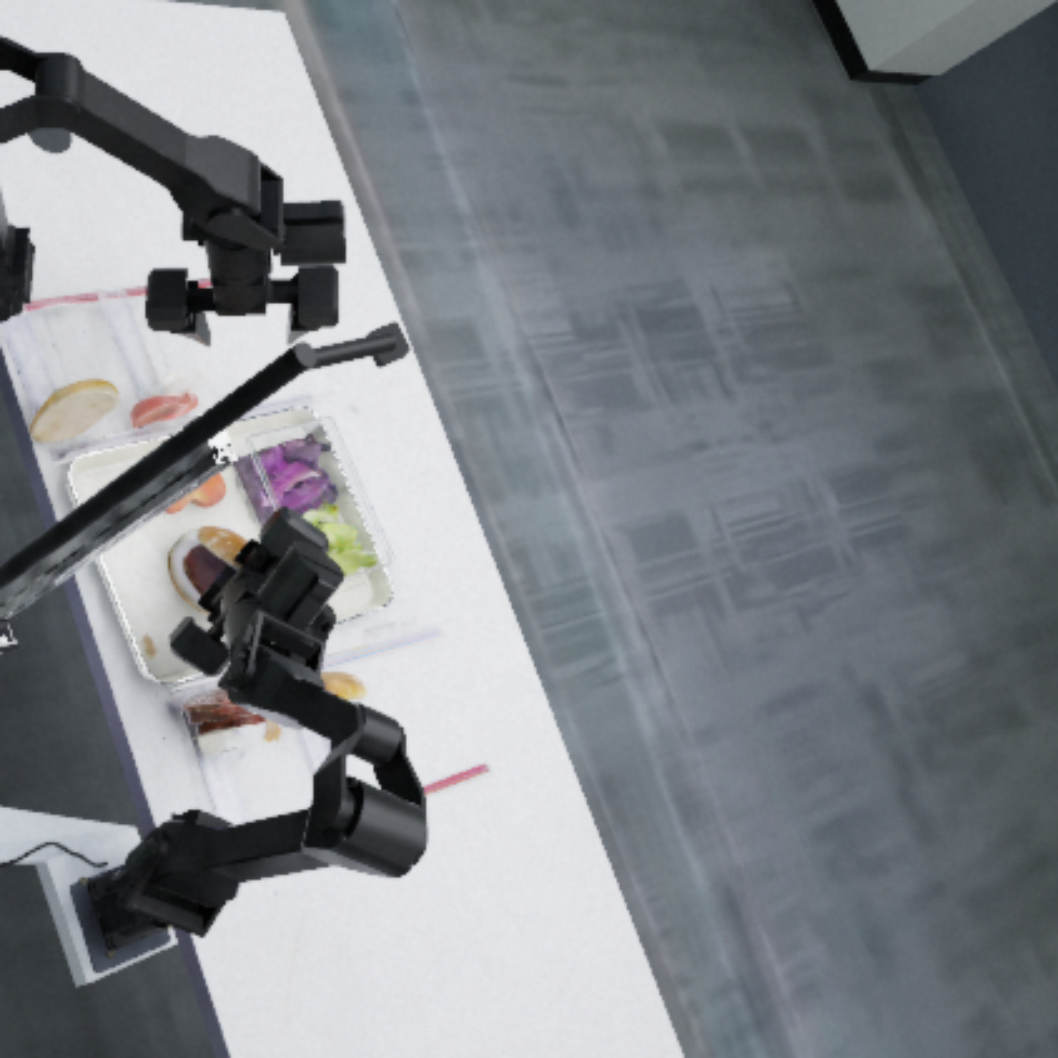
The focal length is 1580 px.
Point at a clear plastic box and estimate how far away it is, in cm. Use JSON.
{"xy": [364, 512], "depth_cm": 181.5}
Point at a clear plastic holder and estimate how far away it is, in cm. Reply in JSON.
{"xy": [119, 302], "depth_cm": 176.8}
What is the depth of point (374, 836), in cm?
114.8
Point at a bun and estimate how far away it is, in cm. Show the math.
Position in the image: (63, 417)
Edges: (30, 431), (114, 388)
Size in pixels = sqrt((114 - 30)**2 + (431 - 388)**2) = 94 px
Real size ~ 9.6 cm
Distance = focal length * real size / size in pixels = 1580 * 9.6 / 94 = 161.4 cm
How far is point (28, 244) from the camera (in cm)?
146.9
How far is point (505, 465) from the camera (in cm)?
321.4
